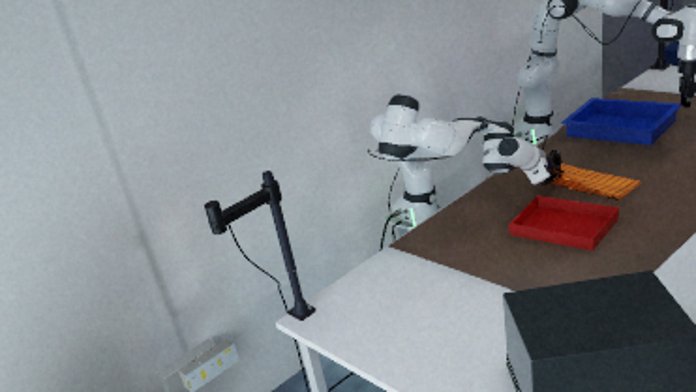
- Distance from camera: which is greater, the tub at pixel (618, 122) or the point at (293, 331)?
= tub at pixel (618, 122)
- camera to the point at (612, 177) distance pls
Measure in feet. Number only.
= 8.6
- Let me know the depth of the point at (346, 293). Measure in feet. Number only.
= 7.4
